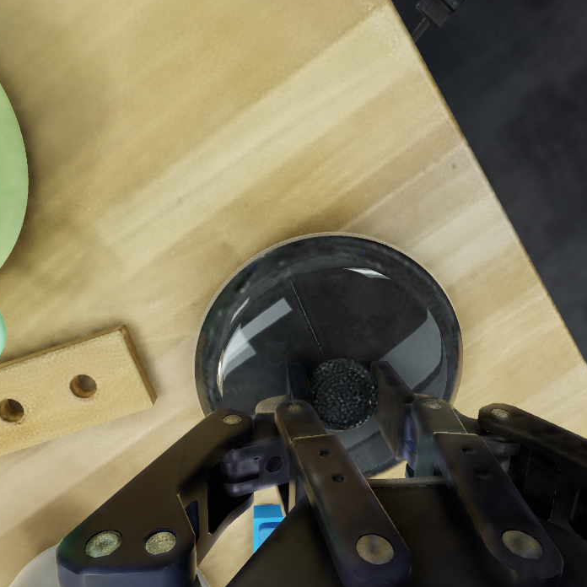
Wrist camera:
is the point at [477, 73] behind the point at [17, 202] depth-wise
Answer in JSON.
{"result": true}
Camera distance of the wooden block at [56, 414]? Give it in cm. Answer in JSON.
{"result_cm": 19.3}
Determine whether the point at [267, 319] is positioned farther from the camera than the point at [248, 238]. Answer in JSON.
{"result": false}
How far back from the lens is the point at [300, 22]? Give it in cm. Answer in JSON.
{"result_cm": 17.3}
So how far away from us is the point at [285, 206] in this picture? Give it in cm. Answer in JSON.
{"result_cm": 19.0}
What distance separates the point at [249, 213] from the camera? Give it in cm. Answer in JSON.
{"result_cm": 18.9}
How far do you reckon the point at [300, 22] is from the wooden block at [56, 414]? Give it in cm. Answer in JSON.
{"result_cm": 20.7}
